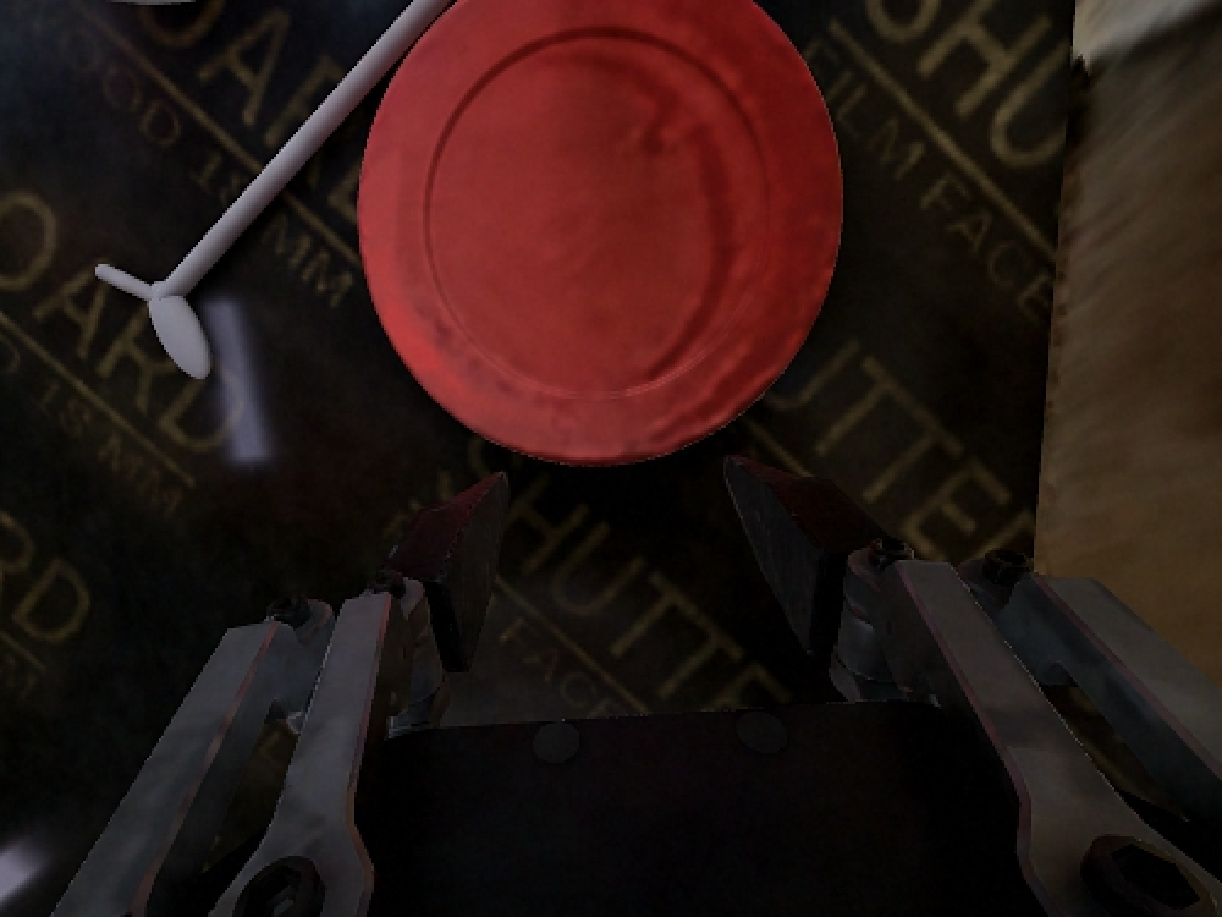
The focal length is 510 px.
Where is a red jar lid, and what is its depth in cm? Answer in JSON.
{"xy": [600, 194], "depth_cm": 13.1}
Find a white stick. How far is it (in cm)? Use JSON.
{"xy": [174, 324], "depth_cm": 15.6}
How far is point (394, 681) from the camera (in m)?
0.058
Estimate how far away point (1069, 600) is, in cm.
5.2
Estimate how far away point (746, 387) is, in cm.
13.5
